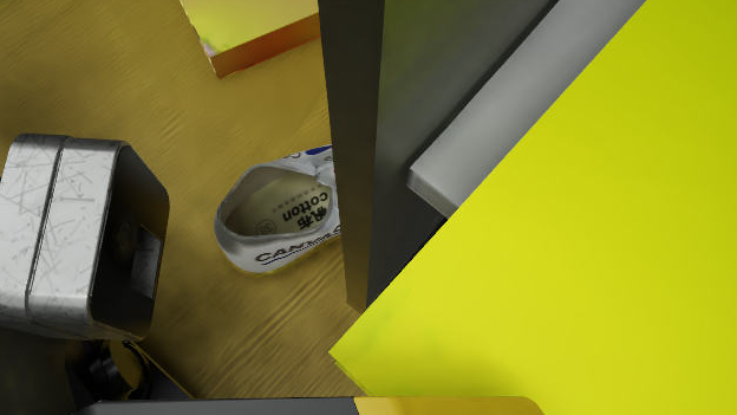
Prompt: Estimate the camera's range to the white canvas shoe seen at <274, 212>.
Response: about 51.7 cm

Prompt: Estimate how far from the lens the surface at <480, 234> is.
Response: about 13.7 cm

Prompt: camera to the surface at <608, 15> distance pls
Response: about 20.9 cm

Prompt: Find the distance between the surface at <687, 103> and the camera.
Response: about 15.1 cm

Prompt: Check whether the distance from the camera to the surface at <643, 408> exceeds 20 cm.
Response: no

Prompt: Tell me how far into the scene the surface at <689, 391> sits, measured from the camera.
Response: about 12.7 cm

Prompt: How far off is the surface at <452, 272> from whoever took this picture?
Response: about 13.4 cm

Prompt: Estimate the camera's range to the surface at <395, 362>.
Response: about 12.7 cm

